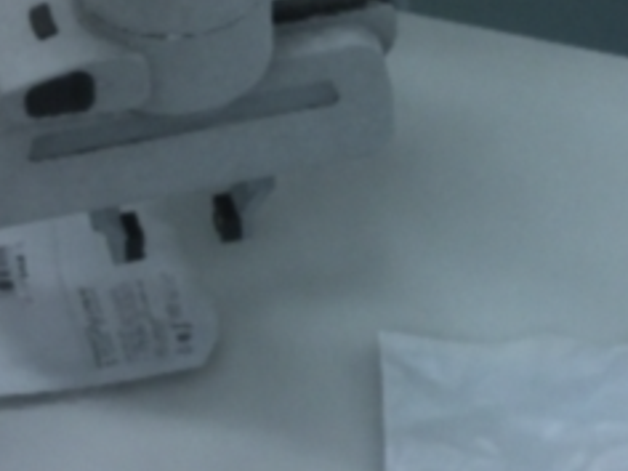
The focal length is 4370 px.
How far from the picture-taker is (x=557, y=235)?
81.13 inches

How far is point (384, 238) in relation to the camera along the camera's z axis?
6.755 ft

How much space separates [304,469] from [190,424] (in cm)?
5.9

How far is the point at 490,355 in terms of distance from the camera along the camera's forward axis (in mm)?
1999

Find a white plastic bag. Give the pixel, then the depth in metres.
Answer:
(467, 469), 1.933 metres

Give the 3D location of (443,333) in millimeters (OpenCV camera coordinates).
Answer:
(60, 45, 2014)

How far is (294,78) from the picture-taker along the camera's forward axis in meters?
1.954

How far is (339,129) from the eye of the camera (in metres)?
1.984

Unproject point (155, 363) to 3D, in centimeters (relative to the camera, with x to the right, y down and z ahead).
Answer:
(-7.2, 5.8, 199.0)

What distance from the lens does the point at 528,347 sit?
2004 mm

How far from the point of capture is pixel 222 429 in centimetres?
197.0

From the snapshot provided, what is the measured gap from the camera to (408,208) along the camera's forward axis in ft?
6.802
